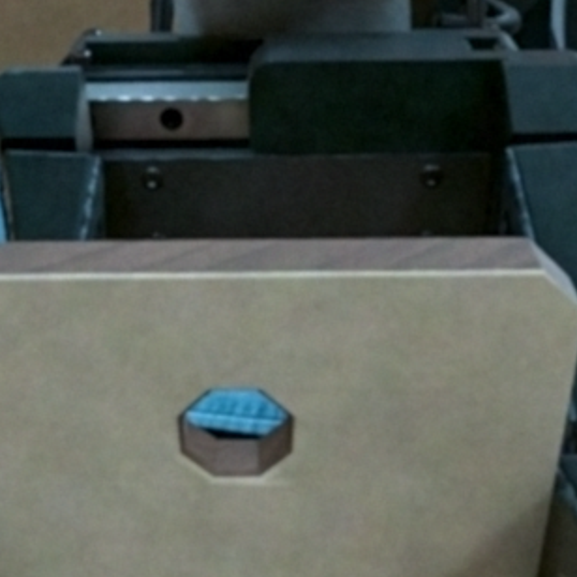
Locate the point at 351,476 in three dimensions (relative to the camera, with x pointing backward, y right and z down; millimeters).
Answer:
(-94, 6, 17)

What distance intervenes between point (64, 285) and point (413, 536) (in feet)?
0.136

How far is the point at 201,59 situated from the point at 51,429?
0.150 metres

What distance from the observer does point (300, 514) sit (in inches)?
3.78

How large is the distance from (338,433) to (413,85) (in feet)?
0.433

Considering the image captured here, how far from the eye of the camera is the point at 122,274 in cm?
8.2

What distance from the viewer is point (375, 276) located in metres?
0.082

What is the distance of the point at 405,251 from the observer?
0.278ft

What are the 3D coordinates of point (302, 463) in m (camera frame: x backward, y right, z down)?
(-0.093, 0.001, 0.016)

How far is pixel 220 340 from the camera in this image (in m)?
0.085

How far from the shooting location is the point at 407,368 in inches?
3.42

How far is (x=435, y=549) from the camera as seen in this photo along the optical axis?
0.324 feet

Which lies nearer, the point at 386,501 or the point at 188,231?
the point at 386,501

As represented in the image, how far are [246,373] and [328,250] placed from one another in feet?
0.042

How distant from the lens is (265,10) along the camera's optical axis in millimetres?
224

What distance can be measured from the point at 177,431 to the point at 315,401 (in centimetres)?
1.3

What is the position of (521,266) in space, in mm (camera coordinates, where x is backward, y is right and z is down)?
(-83, 19, -2)

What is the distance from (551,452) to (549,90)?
12.1cm

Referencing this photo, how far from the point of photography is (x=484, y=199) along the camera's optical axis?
8.76 inches
